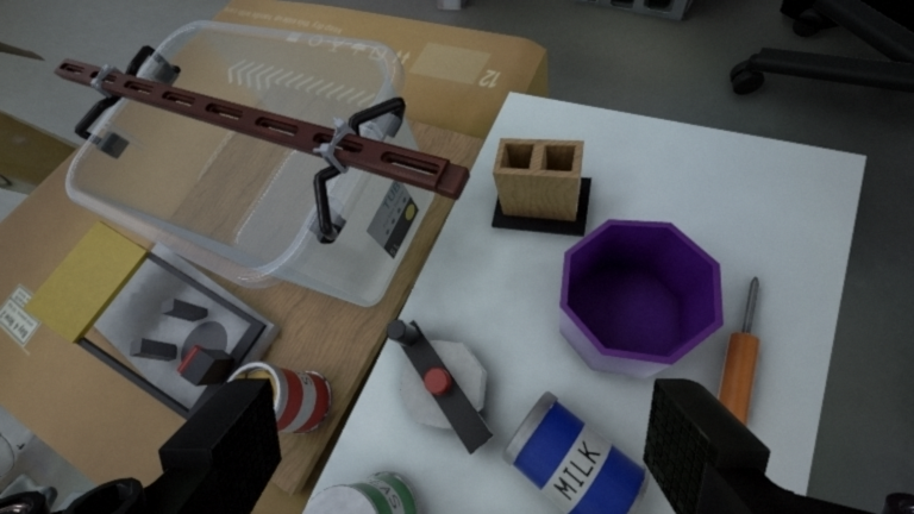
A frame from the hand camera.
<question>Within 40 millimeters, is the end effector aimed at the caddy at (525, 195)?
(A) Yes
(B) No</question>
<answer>(B) No</answer>
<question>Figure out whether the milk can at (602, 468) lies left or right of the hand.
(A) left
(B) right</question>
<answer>(B) right</answer>
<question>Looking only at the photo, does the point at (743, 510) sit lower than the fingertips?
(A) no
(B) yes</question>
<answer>(B) yes</answer>
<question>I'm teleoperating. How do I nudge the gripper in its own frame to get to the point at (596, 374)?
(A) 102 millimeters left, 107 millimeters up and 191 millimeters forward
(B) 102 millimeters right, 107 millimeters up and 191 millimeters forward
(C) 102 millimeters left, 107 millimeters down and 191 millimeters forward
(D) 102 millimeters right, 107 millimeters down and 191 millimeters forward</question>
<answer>(D) 102 millimeters right, 107 millimeters down and 191 millimeters forward</answer>
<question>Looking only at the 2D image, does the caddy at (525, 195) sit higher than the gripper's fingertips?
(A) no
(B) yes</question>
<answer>(B) yes</answer>
